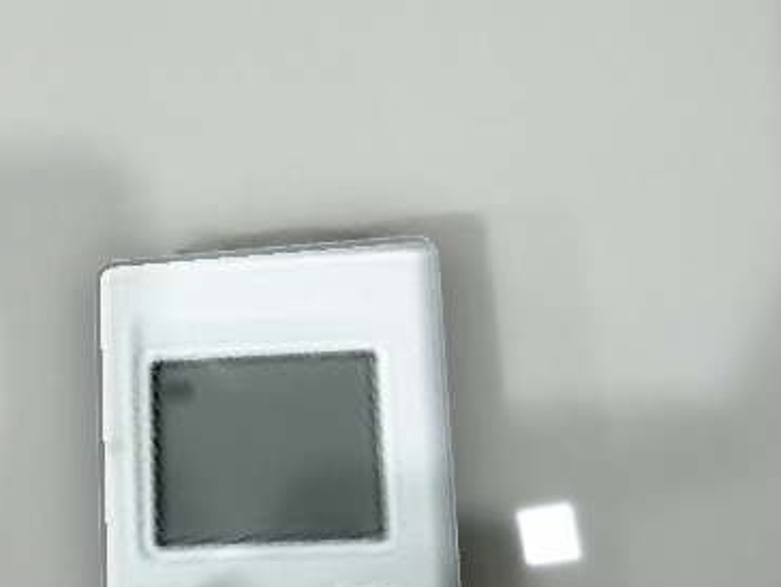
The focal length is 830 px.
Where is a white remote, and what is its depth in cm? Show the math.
Pixel: (332, 433)
Opposite edges: (98, 485), (453, 476)
Size in the image = √((453 − 98)² + (485 − 476)²) = 355 px
Physical size ≈ 5.3 cm
Distance from the camera = focal length × physical size ÷ size in the image = 830 × 5.3 ÷ 355 = 12.4 cm
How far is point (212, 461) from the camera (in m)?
0.123
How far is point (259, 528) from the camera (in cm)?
12.2
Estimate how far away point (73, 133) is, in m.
0.151
